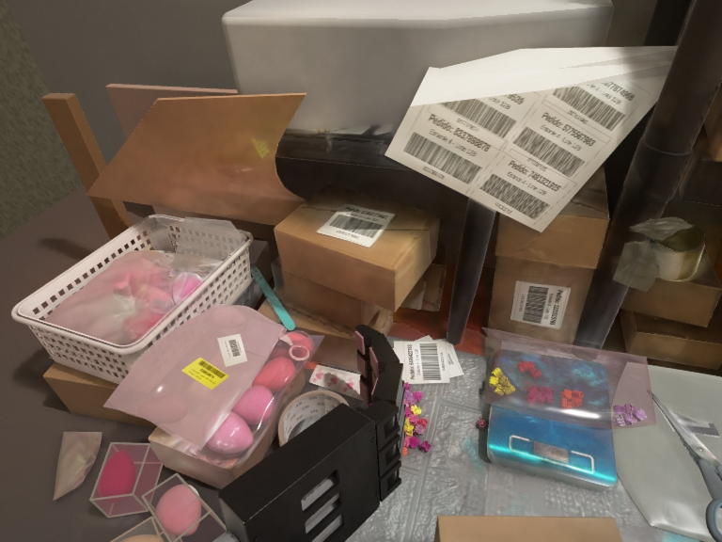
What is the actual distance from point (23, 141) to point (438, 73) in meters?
1.151

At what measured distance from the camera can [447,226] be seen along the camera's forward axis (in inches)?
30.68

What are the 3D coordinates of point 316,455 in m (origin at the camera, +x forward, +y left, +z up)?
(0.360, 0.035, -0.145)

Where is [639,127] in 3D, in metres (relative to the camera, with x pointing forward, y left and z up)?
(0.649, -0.395, 0.203)

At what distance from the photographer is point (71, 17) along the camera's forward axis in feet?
2.865

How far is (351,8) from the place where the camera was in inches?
18.17

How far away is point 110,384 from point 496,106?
53.7 centimetres

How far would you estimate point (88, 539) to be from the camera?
497 millimetres

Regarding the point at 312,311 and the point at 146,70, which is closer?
the point at 312,311

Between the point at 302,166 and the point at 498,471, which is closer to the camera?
the point at 498,471

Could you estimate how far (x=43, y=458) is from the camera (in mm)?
573

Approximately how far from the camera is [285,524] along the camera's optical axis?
0.341m

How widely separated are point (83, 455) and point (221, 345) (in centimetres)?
23.0

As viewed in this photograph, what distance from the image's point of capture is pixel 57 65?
0.955 metres

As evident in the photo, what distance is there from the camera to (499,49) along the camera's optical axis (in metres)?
0.442

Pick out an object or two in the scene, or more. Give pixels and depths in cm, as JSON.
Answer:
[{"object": "white plastic basket", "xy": [151, 226], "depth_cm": 71.5}, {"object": "whitish tape roll", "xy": [300, 407], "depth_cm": 57.8}, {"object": "clear pink bag", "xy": [199, 366], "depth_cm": 49.6}, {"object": "shiny blue box", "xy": [509, 437], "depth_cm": 54.1}, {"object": "parcel", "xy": [321, 249], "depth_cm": 54.2}]

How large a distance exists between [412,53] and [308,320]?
35.7 centimetres
